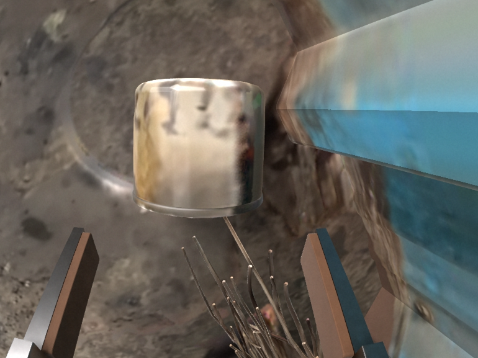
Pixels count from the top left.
- How far is the worn oil filter seen at x=189, y=133 from where the picture was taken? [inches] A rough figure will do.
= 5
